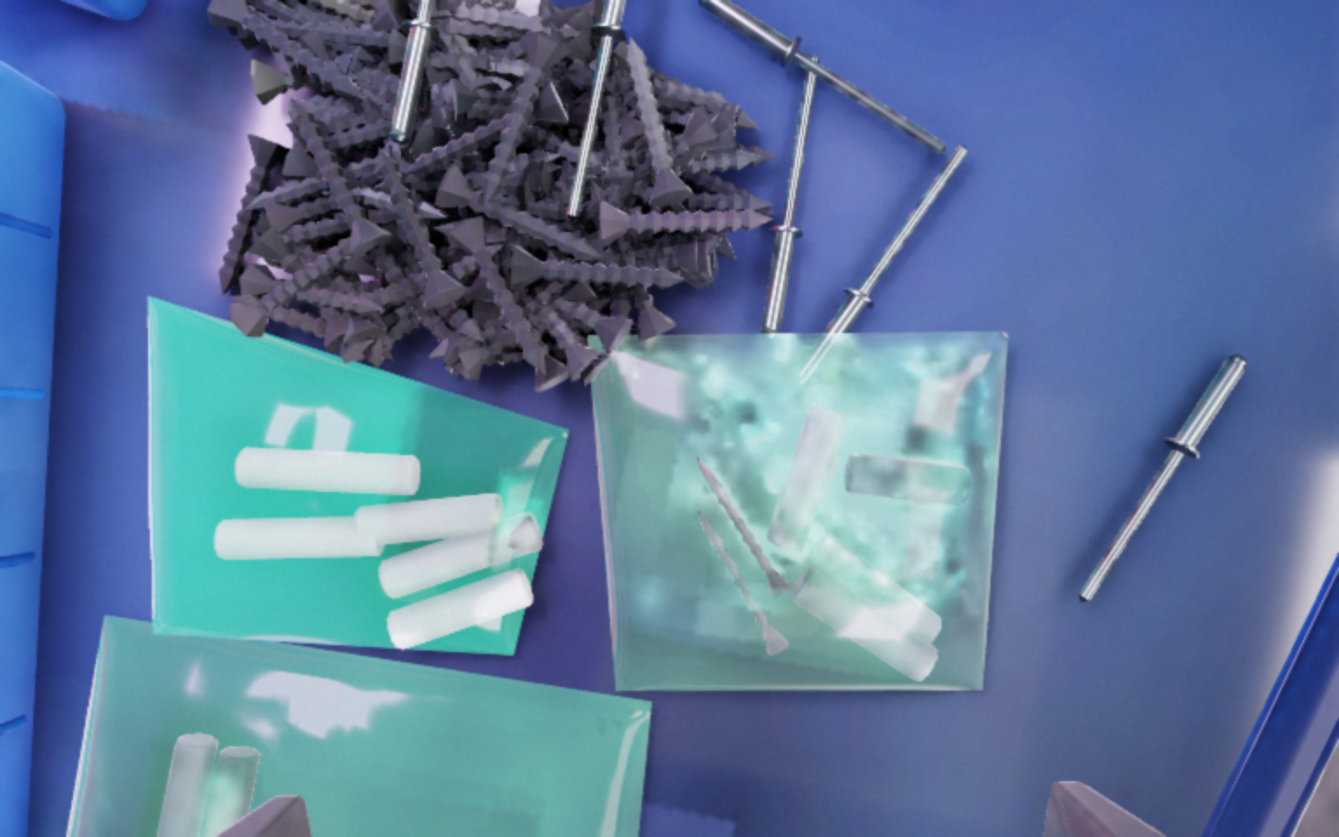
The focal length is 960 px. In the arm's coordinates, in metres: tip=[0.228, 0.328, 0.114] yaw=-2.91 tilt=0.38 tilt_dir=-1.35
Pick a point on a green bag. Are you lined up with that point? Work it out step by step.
Green bag: at (752, 450)
Where the gripper would land: (677, 689)
Error right in the image ≈ 0.013 m
Error up in the image ≈ 0.040 m
Image right, in the arm's axes = (cos(yaw), sin(yaw)) = (cos(-2.91), sin(-2.91)) = (-0.973, -0.230)
Image up, in the arm's axes = (-sin(yaw), cos(yaw)) = (0.230, -0.973)
Move = error right × image right + error up × image up = 0.013 × (-0.973, -0.230) + 0.040 × (0.230, -0.973) = (-0.003, -0.042) m
Goal = tip + move = (0.228, 0.328) + (-0.003, -0.042) = (0.225, 0.286) m
Distance to move = √((-0.003)² + (-0.042)²) = 0.042 m
Lined up (within 0.02 m)? 0.042 ≥ 0.02, so no
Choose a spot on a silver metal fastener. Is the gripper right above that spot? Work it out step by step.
Silver metal fastener: at (783, 257)
Where the gripper would land: (677, 689)
Error right in the image ≈ 0.019 m
Error up in the image ≈ 0.072 m
Image right, in the arm's axes = (cos(yaw), sin(yaw)) = (cos(-2.91), sin(-2.91)) = (-0.973, -0.230)
Image up, in the arm's axes = (-sin(yaw), cos(yaw)) = (0.230, -0.973)
Move = error right × image right + error up × image up = 0.019 × (-0.973, -0.230) + 0.072 × (0.230, -0.973) = (-0.002, -0.074) m
Goal = tip + move = (0.228, 0.328) + (-0.002, -0.074) = (0.226, 0.254) m
Distance to move = √((-0.002)² + (-0.074)²) = 0.074 m
Lined up (within 0.02 m)? 0.074 ≥ 0.02, so no
